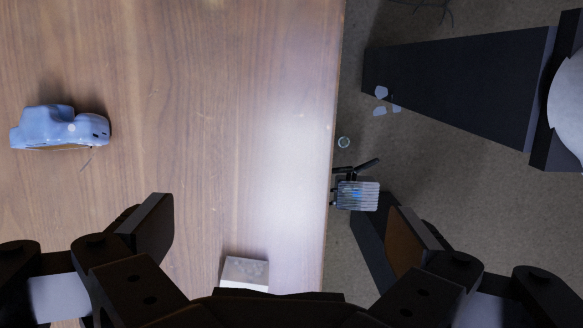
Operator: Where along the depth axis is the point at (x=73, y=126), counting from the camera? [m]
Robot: 0.353
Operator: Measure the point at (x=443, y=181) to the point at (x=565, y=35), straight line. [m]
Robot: 1.042
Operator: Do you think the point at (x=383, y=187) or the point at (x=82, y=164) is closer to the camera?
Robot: point at (x=82, y=164)
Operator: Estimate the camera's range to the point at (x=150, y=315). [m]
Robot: 0.068
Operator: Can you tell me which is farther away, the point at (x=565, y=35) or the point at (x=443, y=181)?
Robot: point at (x=443, y=181)
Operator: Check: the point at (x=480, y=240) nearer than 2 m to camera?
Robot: Yep
